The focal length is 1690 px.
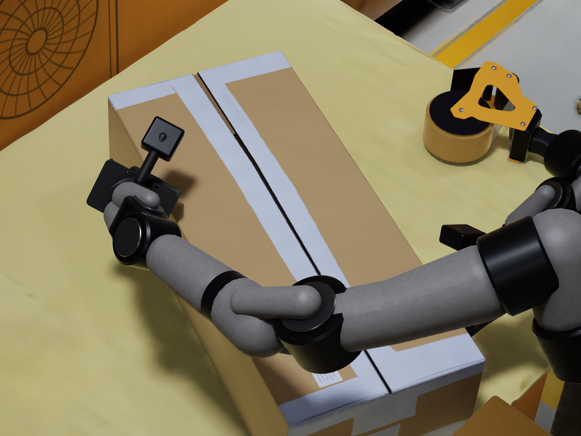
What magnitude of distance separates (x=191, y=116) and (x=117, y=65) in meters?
0.323

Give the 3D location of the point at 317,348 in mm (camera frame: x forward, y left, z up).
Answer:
(1750, -27, -135)

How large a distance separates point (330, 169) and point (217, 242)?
199 millimetres

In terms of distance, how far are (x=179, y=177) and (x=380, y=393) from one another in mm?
421

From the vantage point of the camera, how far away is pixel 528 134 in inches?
95.39

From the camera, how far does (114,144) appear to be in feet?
7.681

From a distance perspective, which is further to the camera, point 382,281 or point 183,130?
point 183,130

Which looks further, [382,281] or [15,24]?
[15,24]

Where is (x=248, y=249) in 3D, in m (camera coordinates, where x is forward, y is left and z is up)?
(2.127, 0.052, -0.040)

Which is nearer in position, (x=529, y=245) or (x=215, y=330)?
(x=529, y=245)

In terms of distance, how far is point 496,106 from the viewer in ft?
8.291

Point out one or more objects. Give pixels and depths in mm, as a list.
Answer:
- orange tape dispenser gun (452, 121): 2428 mm

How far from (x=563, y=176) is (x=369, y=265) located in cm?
26.4

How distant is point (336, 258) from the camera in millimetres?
2126

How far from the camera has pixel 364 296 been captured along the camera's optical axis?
174.4 cm

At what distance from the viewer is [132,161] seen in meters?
2.276

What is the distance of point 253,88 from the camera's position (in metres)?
2.328

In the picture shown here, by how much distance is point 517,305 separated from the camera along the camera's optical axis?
1.703m
